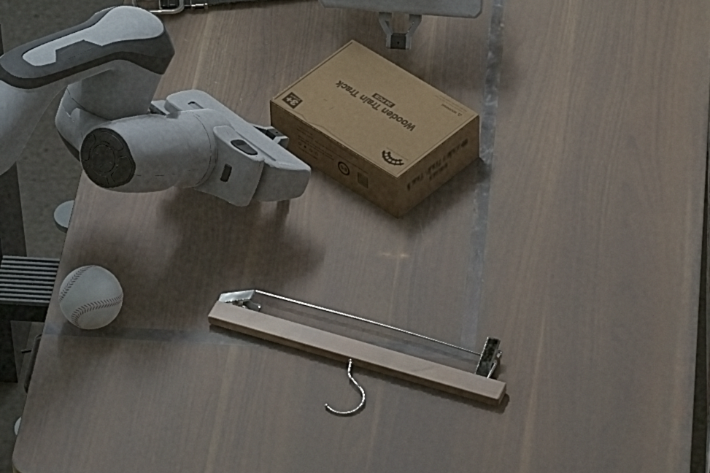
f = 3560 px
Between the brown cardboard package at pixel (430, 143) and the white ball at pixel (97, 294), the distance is 0.4 m.
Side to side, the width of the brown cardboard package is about 0.2 m.
